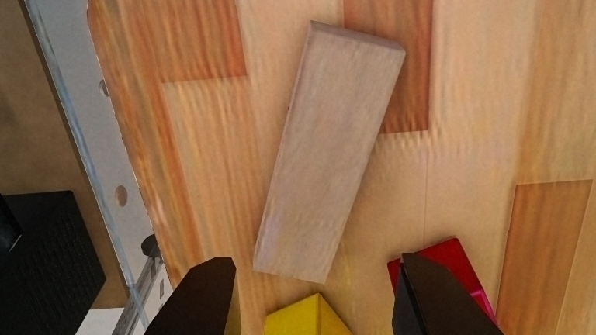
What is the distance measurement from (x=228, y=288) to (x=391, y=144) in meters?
0.081

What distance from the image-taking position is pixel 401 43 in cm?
14.0

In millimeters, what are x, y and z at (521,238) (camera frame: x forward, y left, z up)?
(175, -88, -28)

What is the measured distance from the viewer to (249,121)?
0.502 ft

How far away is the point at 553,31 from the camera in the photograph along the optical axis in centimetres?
13.8

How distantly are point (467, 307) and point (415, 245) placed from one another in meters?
0.082

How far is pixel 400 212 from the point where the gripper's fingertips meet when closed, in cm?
6.2

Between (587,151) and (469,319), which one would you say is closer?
(469,319)

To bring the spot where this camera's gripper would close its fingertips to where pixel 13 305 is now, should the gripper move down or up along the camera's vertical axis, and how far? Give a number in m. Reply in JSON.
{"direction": "down", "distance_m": 0.113}

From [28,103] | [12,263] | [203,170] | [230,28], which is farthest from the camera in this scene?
[28,103]

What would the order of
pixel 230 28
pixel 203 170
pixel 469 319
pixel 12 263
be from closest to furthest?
pixel 469 319 → pixel 230 28 → pixel 203 170 → pixel 12 263

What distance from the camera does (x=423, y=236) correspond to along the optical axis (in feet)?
0.573

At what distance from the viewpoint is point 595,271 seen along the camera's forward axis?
0.597ft

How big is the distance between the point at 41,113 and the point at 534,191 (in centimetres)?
56.0

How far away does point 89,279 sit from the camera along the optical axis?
0.613 meters

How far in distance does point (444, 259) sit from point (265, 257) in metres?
0.066

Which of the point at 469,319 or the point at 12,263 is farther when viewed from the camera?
the point at 12,263

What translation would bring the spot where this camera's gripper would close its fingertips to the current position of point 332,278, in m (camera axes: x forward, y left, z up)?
(0.065, -0.009, -0.014)

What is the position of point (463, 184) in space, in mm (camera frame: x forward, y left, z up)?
(163, -61, -6)

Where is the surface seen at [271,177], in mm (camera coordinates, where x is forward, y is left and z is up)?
(163, 10, -4)

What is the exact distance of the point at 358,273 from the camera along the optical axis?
18.4 cm

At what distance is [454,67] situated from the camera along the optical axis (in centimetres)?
14.3

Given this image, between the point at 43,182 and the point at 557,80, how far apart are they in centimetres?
61.8

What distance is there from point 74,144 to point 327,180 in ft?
1.715

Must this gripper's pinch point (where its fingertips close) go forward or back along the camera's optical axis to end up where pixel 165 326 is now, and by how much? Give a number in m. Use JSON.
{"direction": "back", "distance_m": 0.030}

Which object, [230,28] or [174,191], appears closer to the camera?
[230,28]

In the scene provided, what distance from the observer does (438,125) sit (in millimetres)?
153
